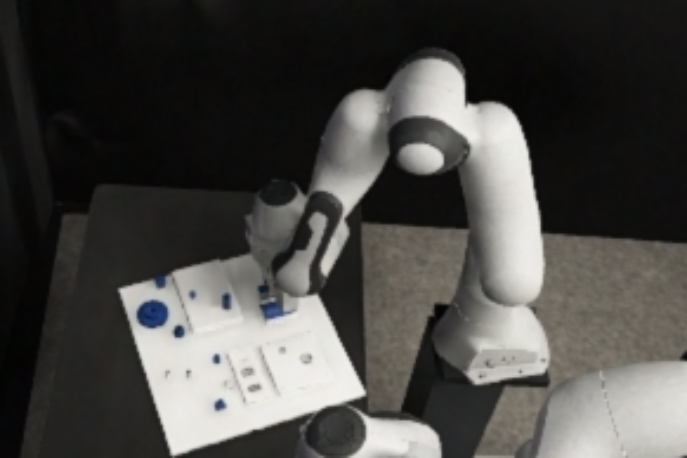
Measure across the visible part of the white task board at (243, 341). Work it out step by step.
Actual span ≈ 38.2 cm
Opposite edges: (146, 372), (327, 315)
Span in pixels = √((327 - 146)² + (372 - 315)²) = 190 px
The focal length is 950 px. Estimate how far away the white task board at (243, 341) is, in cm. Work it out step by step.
Depth = focal length · actual span / span in pixels = 950 · 38.2 / 190 = 191.0 cm
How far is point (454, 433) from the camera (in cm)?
201.3
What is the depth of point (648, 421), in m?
1.008
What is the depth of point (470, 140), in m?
1.416
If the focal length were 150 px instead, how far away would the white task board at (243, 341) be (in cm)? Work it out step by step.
Depth = focal length · actual span / span in pixels = 150 · 38.2 / 190 = 30.2 cm
